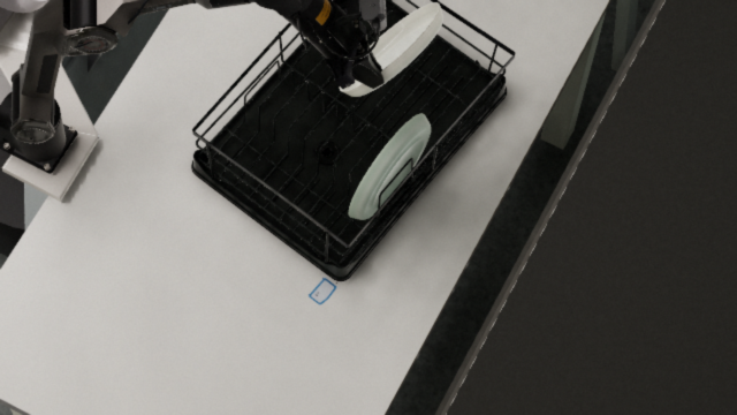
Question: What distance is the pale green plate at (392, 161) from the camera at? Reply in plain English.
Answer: Seen from the camera, the pale green plate at (392, 161) lies at a depth of 2.80m.

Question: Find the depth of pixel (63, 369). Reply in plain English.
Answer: The depth at pixel (63, 369) is 2.86m.

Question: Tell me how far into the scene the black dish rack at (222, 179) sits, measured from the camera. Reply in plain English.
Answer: From the lens, the black dish rack at (222, 179) is about 2.95m away.

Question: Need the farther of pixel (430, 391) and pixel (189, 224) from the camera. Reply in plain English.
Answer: Between pixel (430, 391) and pixel (189, 224), the one lying at greater depth is pixel (430, 391).

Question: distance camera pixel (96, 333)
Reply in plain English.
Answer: The image puts pixel (96, 333) at a depth of 2.88m.

